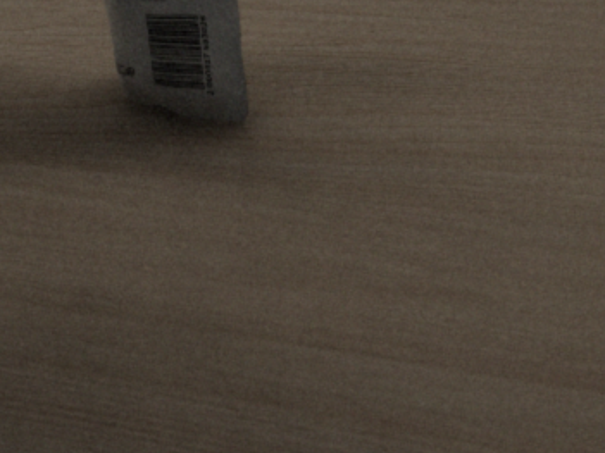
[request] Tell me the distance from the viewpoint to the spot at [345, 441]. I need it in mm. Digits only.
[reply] 232
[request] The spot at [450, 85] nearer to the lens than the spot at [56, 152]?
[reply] Nope
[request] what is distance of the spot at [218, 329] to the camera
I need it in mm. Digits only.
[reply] 272
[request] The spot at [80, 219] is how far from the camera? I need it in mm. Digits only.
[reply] 331
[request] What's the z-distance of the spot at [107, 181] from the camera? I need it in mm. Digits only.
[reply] 359
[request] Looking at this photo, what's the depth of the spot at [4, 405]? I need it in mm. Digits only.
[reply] 242
